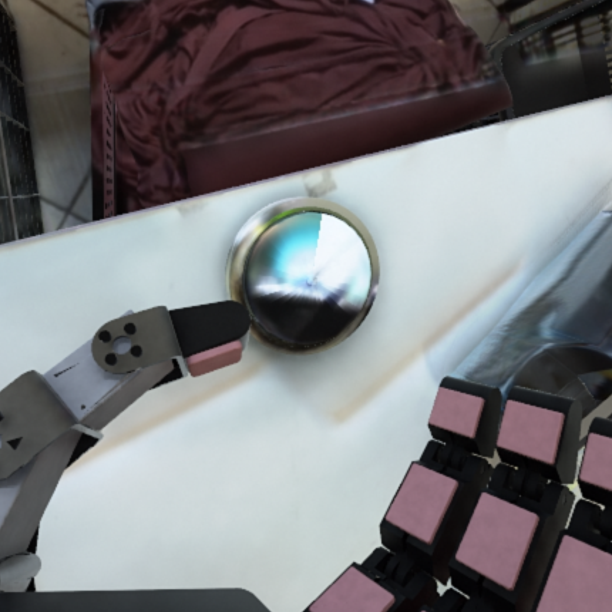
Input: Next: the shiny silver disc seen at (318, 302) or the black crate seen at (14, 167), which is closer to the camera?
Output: shiny silver disc
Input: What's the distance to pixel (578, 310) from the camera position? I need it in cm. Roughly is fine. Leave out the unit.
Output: 30
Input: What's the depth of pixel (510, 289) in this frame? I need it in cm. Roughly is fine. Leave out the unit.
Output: 34
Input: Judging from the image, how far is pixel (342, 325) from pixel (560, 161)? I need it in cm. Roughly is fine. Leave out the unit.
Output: 19
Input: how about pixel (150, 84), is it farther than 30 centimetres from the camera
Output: yes
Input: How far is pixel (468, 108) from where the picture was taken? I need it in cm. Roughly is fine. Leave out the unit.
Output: 74
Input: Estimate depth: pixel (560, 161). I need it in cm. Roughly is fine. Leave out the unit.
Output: 33
